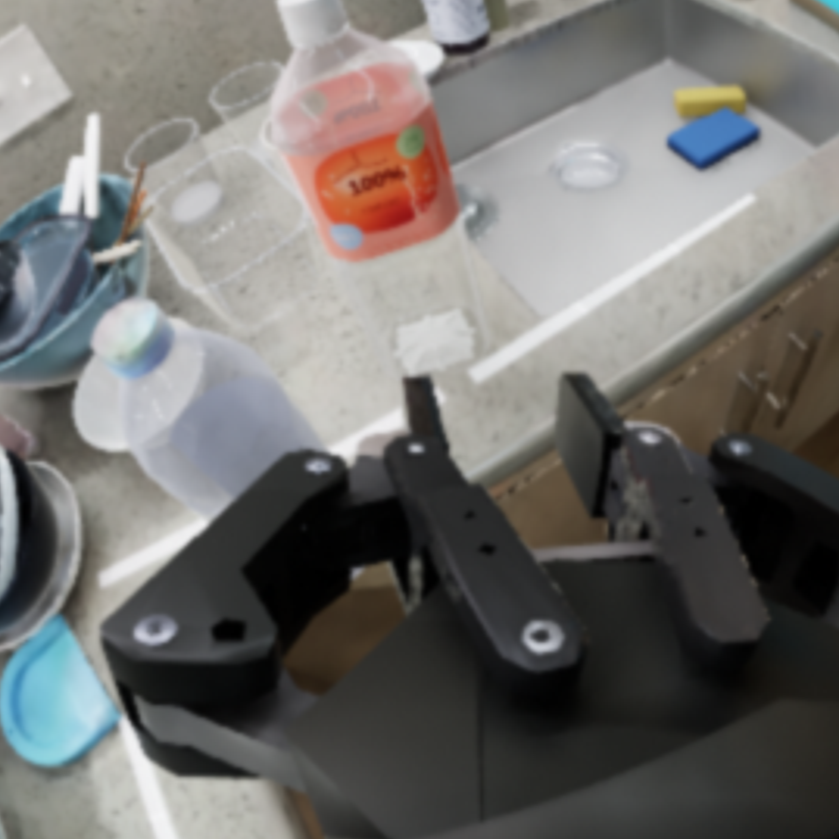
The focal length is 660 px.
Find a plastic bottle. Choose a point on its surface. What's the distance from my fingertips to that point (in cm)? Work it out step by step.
Where the fingertips would meet: at (493, 408), depth: about 17.0 cm
Plastic bottle: at (363, 116), depth: about 32.2 cm
Ahead = object depth - fingertip depth = 32.2 - 17.0 = 15.2 cm
Right of the fingertips: about -3.4 cm
Down from the fingertips: about -13.5 cm
Total distance = sqrt(ahead^2 + right^2 + down^2) = sqrt(15.2^2 + (-3.4)^2 + (-13.5)^2) = 20.6 cm
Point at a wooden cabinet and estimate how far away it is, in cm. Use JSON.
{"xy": [831, 304], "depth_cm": 64.6}
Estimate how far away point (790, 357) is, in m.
0.690
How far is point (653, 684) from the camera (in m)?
0.067
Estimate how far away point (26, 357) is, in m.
0.512
